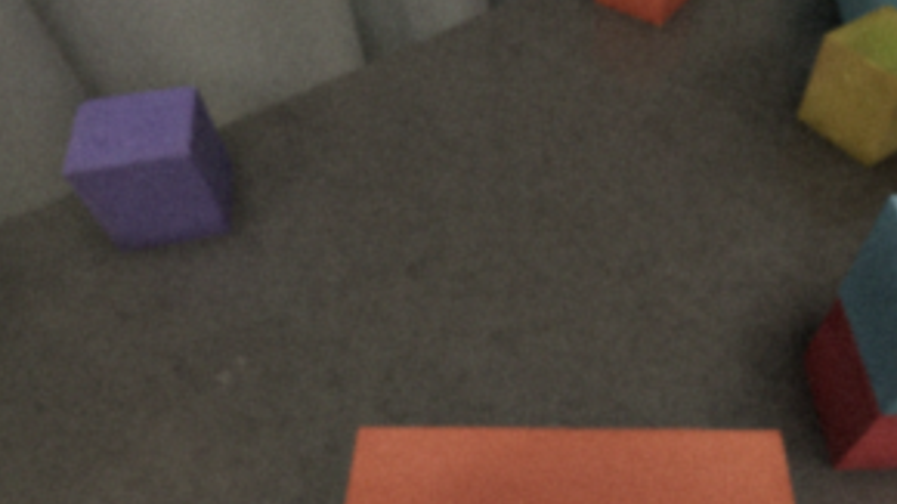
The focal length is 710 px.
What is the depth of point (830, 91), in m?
0.439
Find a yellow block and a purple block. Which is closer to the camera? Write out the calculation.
Yellow block: at (861, 91), depth ~ 42.0 cm
Purple block: at (140, 143), depth ~ 36.5 cm
Depths: 36.5 < 42.0
Closer to the camera: purple block
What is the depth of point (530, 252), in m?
0.402
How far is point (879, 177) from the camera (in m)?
0.439
